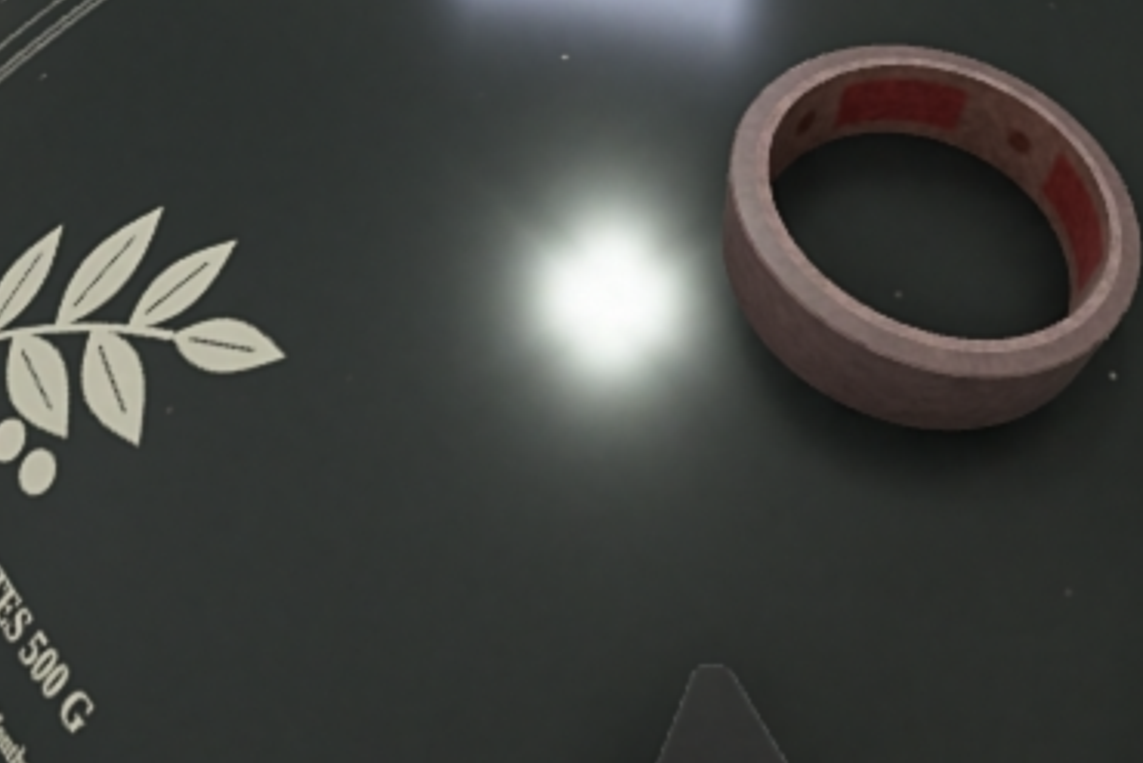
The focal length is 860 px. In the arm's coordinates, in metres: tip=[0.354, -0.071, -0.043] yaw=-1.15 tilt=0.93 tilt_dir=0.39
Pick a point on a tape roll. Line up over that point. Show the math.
Tape roll: at (881, 97)
Spot straight below the gripper: (697, 723)
Gap right in the picture ≈ 0.048 m
Gap up in the picture ≈ 0.145 m
Picture right, in the arm's axes = (cos(yaw), sin(yaw)) = (cos(-1.15), sin(-1.15)) = (0.408, -0.913)
Picture up, in the arm's axes = (-sin(yaw), cos(yaw)) = (0.913, 0.408)
Move = gap right × picture right + gap up × picture up = 0.048 × (0.408, -0.913) + 0.145 × (0.913, 0.408) = (0.152, 0.015) m
Goal = tip + move = (0.354, -0.071) + (0.152, 0.015) = (0.506, -0.056) m
Length of the move = √(0.152² + 0.015²) = 0.153 m
Lined up before moving (within 0.02 m)? 0.153 ≥ 0.02, so no
